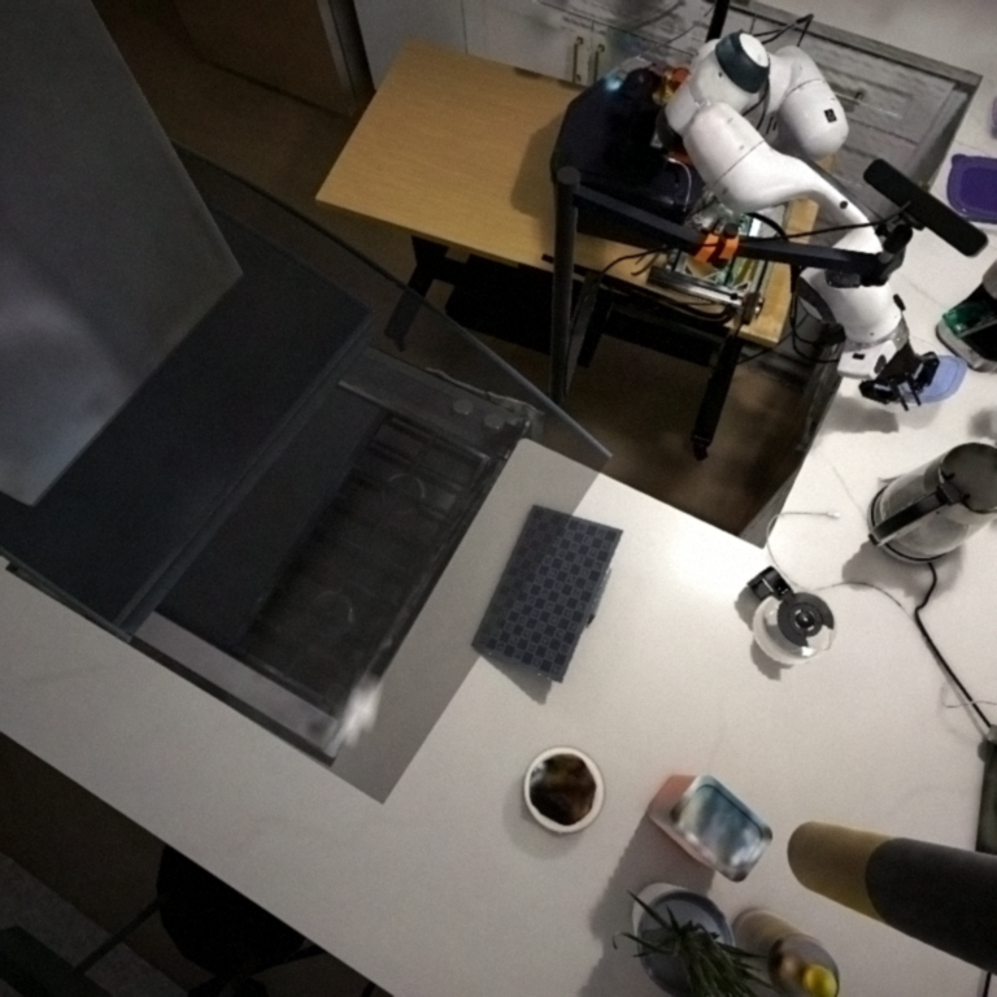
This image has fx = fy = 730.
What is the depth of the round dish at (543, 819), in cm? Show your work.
Real size ≈ 13.6 cm
Edges: (521, 789), (606, 789)
Size in pixels = 606 − 521 = 85 px
Distance from the camera = focal length × real size / size in pixels = 730 × 13.6 / 85 = 116.8 cm
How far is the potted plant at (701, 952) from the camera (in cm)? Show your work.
Real size ≈ 12.3 cm
Edges: (666, 992), (728, 922)
Size in pixels = √((728 − 666)² + (992 − 922)²) = 94 px
Distance from the camera = focal length × real size / size in pixels = 730 × 12.3 / 94 = 95.5 cm
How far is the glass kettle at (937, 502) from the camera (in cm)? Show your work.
Real size ≈ 15.0 cm
Edges: (918, 467), (960, 543)
Size in pixels = √((960 − 918)² + (543 − 467)²) = 87 px
Distance from the camera = focal length × real size / size in pixels = 730 × 15.0 / 87 = 125.9 cm
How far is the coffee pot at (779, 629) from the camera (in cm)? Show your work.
Real size ≈ 13.5 cm
Edges: (766, 654), (804, 588)
Size in pixels = √((804 − 766)² + (654 − 588)²) = 76 px
Distance from the camera = focal length × real size / size in pixels = 730 × 13.5 / 76 = 129.7 cm
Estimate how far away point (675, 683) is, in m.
1.295
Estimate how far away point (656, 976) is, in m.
0.993
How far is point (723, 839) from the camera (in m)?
1.009
